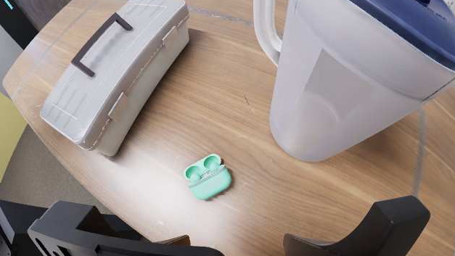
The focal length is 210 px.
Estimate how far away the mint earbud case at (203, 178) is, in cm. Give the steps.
True size ≈ 5.9 cm
Endpoints: (189, 187), (226, 167)
Size in the image = sqrt((226 - 189)^2 + (187 - 167)^2) = 42 px
Depth = focal length * true size / size in the image = 210 * 5.9 / 42 = 29.5 cm
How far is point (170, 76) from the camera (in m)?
0.375
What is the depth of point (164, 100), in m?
0.357
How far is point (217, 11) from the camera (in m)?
0.440
